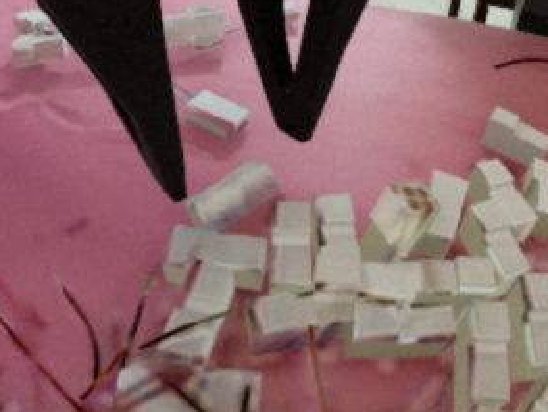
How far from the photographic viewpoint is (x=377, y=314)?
9.7 cm

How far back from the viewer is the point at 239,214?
0.121 m

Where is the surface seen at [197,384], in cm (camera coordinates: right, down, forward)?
(-1.4, 3.6, 8.5)

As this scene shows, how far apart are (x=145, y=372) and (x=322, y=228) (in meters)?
0.056

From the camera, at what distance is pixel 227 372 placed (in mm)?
88

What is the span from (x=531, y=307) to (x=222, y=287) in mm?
74

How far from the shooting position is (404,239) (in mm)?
106

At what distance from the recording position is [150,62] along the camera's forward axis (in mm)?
73

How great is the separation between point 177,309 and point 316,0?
0.078 metres

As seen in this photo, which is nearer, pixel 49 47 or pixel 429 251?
pixel 429 251

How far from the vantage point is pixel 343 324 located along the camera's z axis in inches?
3.91

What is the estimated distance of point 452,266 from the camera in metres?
0.107

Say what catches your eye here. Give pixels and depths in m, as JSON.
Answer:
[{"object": "off-white stepped block", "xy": [245, 187], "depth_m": 0.121}]

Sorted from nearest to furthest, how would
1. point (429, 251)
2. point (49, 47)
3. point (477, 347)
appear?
1. point (477, 347)
2. point (429, 251)
3. point (49, 47)

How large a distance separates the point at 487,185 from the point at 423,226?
0.116 feet

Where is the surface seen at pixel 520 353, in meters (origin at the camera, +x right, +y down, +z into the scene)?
(0.060, 0.038, 0.096)

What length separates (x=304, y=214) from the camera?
116 mm

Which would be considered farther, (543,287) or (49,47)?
(49,47)
